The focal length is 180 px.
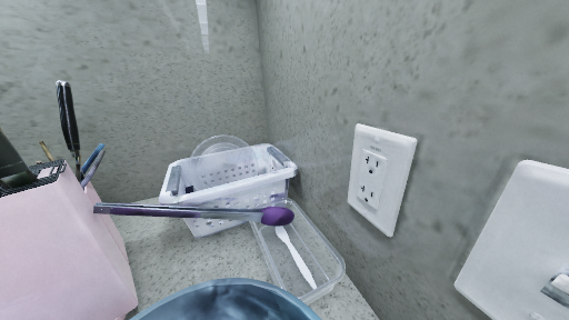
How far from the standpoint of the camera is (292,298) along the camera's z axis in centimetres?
18.3

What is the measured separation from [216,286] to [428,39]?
0.992 ft

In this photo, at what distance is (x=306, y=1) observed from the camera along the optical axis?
10.36 inches

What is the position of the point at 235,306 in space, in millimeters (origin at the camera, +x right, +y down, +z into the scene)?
(-57, 169, 206)

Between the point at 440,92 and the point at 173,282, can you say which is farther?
the point at 173,282

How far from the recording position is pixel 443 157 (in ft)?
0.455

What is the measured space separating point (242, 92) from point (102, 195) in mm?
494

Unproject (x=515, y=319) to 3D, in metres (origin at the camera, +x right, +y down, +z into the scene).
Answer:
(0.147, 0.102, 0.114)

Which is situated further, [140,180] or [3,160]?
[140,180]

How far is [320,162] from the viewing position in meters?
0.318

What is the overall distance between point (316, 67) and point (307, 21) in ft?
0.228

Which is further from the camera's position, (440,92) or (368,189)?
(368,189)

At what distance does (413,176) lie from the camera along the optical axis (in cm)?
16.4

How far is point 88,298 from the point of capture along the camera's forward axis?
22.7cm

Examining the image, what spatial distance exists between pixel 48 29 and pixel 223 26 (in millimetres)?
349

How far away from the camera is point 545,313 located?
0.334ft

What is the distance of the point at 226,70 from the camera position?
0.504 meters
